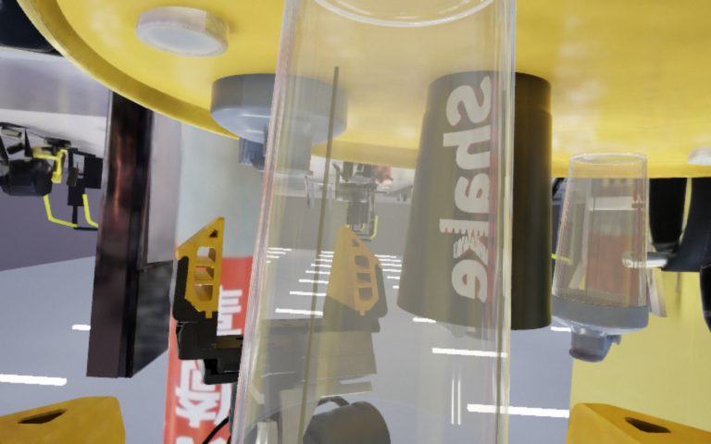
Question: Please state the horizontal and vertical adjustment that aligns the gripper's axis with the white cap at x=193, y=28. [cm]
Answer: left 6.1 cm and up 8.4 cm

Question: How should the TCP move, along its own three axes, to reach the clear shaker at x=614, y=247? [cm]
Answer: right 25.1 cm, down 9.4 cm and forward 30.8 cm

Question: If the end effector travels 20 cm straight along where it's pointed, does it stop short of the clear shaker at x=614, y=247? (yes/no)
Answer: yes

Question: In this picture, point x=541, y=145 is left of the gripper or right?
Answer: right

